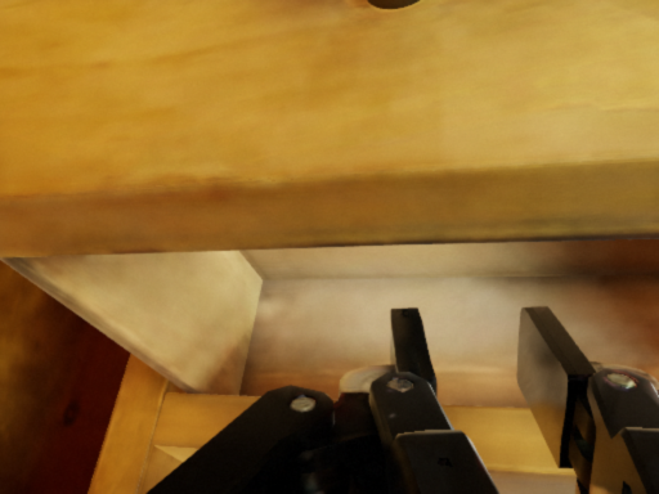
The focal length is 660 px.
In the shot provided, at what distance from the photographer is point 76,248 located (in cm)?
12.8

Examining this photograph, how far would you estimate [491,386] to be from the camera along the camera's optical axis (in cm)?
22.4

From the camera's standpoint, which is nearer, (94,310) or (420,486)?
(420,486)

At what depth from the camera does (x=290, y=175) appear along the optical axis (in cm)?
9.9

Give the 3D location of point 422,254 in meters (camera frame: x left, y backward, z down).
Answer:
(-0.033, -0.237, 0.003)

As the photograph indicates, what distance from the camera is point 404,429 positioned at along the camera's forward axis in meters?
0.107

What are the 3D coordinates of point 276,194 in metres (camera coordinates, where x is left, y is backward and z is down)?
(0.008, -0.103, -0.008)

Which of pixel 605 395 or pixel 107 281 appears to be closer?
pixel 605 395

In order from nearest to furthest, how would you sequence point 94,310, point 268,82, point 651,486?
point 651,486, point 268,82, point 94,310

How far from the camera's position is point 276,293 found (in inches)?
10.55

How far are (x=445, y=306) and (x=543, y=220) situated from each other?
0.486ft

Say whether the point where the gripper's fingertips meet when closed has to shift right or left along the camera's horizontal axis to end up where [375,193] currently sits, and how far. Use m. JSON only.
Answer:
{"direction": "left", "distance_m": 0.028}

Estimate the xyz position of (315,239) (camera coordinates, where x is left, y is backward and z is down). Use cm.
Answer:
(0.2, -11.3, -0.1)

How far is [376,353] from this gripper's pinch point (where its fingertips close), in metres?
0.078

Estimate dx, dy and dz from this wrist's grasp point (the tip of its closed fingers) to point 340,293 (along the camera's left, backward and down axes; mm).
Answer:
(30, -92, -6)

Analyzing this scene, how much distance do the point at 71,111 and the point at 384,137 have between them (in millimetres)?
62

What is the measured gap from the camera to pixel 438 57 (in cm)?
10.3

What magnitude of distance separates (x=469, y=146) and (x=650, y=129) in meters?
0.023

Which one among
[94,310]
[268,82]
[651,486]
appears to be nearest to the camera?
[651,486]

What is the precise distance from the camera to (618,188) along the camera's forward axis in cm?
9.0

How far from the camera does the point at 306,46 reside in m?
0.113

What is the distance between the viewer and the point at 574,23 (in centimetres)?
9.9

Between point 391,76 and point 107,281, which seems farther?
point 107,281

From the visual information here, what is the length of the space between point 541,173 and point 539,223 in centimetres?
1.2

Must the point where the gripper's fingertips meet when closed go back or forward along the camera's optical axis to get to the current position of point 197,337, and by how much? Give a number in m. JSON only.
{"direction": "forward", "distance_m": 0.054}

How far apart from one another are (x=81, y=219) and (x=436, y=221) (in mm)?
63
